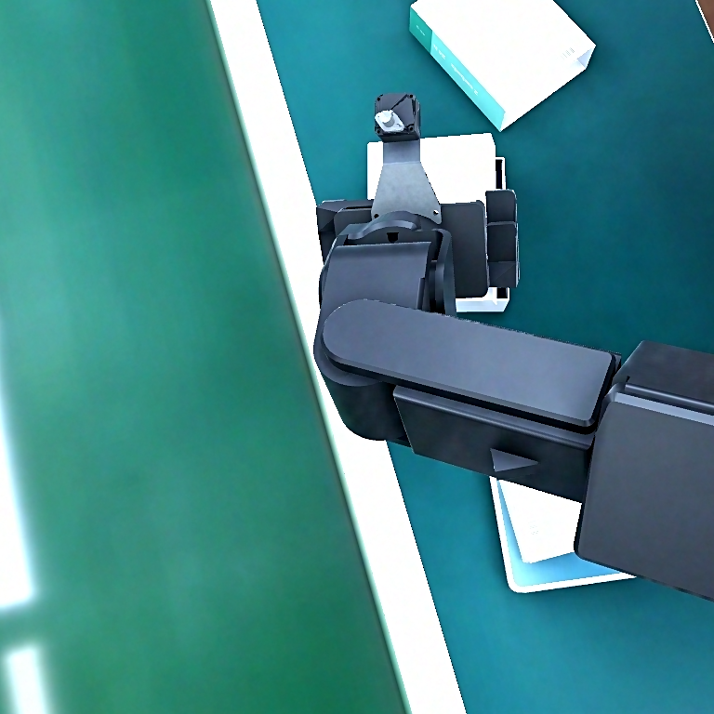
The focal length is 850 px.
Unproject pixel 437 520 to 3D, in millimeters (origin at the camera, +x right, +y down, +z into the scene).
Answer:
(63, 128, 670)

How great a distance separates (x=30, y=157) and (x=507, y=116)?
0.421 m

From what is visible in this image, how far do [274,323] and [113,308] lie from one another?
0.137 meters

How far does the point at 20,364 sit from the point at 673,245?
55.4 cm

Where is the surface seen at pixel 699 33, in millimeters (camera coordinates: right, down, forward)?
(303, -287, 756)

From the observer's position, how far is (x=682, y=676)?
2.092ft

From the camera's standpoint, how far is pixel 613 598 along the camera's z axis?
0.652m

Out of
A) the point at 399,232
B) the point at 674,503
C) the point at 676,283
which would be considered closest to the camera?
the point at 674,503

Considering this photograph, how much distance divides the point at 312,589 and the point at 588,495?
343 mm

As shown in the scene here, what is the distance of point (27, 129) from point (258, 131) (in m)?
0.208

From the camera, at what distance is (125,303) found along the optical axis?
721 mm

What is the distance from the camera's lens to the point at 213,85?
76.4cm

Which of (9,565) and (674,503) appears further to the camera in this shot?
(9,565)

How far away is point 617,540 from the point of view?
0.370 m

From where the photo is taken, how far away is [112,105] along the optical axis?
0.763 meters

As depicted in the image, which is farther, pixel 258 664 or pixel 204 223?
pixel 204 223

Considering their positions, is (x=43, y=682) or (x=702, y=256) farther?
(x=702, y=256)

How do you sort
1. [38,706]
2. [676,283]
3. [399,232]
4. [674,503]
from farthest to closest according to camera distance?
1. [676,283]
2. [38,706]
3. [399,232]
4. [674,503]

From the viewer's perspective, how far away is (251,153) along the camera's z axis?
748 mm

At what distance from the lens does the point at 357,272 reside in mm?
485

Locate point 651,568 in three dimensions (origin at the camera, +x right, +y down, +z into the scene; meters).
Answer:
(0.126, 0.091, 0.366)

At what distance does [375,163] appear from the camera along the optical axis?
666 mm

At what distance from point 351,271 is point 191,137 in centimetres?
33.6
